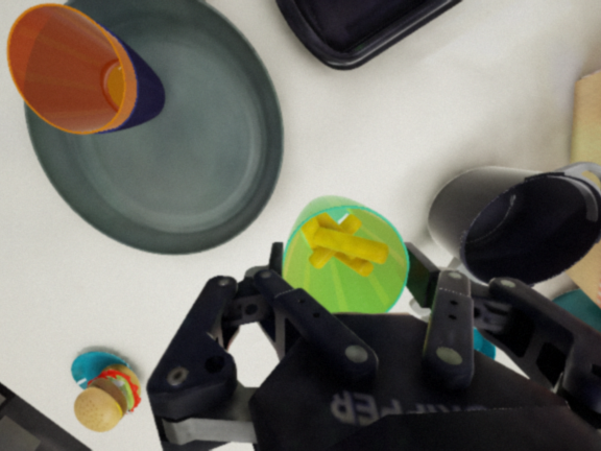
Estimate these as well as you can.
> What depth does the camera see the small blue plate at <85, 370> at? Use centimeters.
Somewhere near 37.8cm.
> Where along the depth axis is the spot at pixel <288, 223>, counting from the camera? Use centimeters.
The depth is 32.6cm.
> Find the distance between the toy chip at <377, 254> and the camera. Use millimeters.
Close to 164mm.
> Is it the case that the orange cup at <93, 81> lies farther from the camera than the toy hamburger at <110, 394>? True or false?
false
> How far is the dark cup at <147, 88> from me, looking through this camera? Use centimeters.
That's 20.3cm.
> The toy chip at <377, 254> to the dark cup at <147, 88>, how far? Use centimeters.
approx 21.7cm
